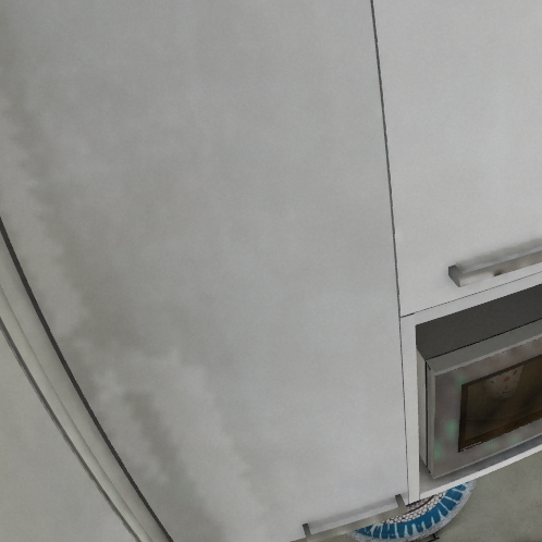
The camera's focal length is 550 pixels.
(1) Check: point [120, 422] nearer than 350 mm to camera?
Solution: No
(2) Range to point [450, 57]?
Solution: Estimated at 492 mm.
(3) Along the viewing direction, how far away is point [159, 224]?
Solution: Its depth is about 527 mm.
(4) Give me the direct distance from point [450, 57] to point [528, 39].
Solution: Best guess: 98 mm.
